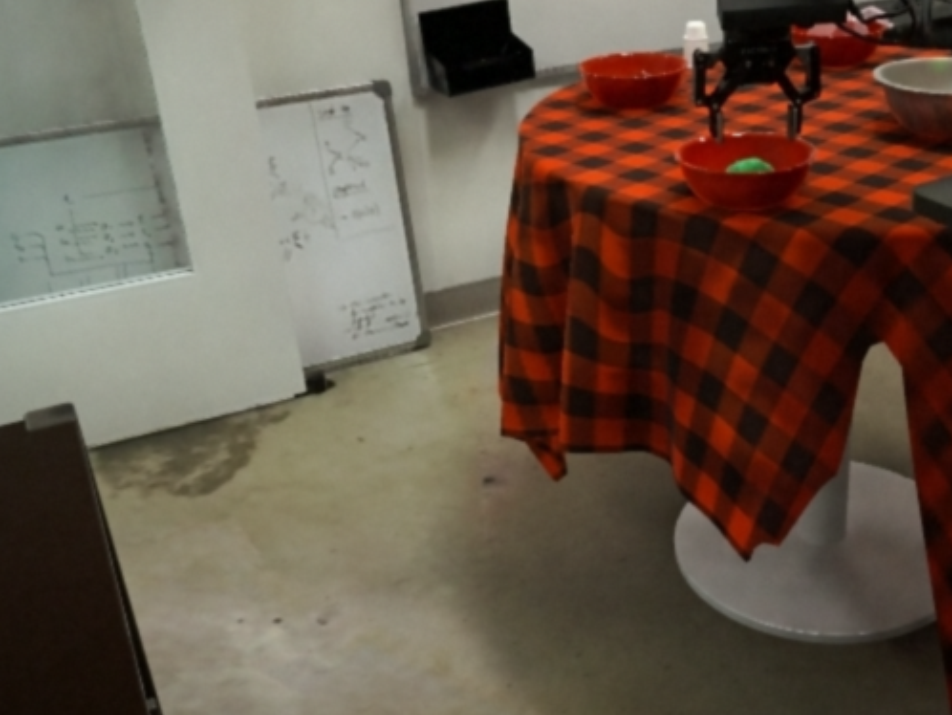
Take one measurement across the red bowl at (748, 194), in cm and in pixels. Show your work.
Physical size ≈ 13.9 cm
Edge pixels: (682, 171), (808, 171)
Size in pixels = 808 − 682 = 126 px
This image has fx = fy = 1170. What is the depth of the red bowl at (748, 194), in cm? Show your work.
Distance from the camera = focal length × physical size ÷ size in pixels = 1170 × 13.9 ÷ 126 = 129.1 cm
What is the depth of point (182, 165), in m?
2.195
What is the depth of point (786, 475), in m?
1.320
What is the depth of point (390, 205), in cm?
255.4
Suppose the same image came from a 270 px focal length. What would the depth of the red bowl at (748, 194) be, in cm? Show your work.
Distance from the camera = focal length × physical size ÷ size in pixels = 270 × 13.9 ÷ 126 = 29.8 cm
